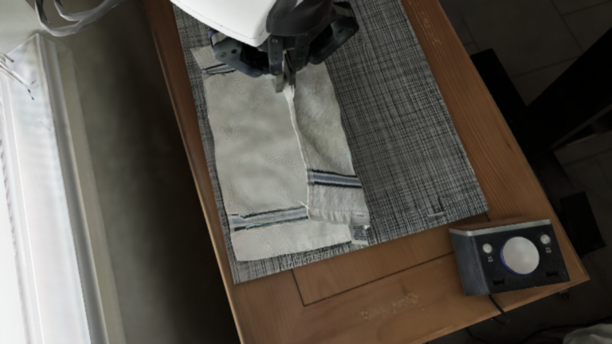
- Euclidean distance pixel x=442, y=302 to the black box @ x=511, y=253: 10.2 cm
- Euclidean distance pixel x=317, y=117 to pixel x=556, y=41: 121.1 cm
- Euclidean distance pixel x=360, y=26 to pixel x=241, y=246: 35.8 cm
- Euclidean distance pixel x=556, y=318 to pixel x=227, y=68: 103.3 cm
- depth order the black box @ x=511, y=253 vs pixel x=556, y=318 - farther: pixel x=556, y=318
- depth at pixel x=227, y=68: 60.4 cm
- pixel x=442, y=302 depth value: 51.2 cm
